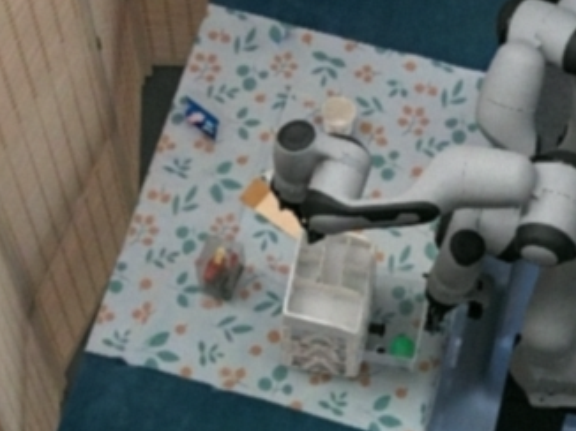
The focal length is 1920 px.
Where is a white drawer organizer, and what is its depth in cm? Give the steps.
Pixel: (320, 318)
Opposite edges: (341, 374), (368, 236)
Span in the image = √((368 - 341)² + (374 - 236)²) = 141 px
True span ≈ 30.3 cm
Depth = focal length · true span / span in the image = 1920 · 30.3 / 141 = 412.6 cm
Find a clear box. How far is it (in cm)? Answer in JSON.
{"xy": [225, 260], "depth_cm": 394.7}
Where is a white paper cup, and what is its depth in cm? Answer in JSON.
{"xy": [340, 117], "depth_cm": 423.7}
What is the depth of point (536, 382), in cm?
389.7
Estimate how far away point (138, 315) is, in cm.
400.8
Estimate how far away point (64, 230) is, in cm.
435.3
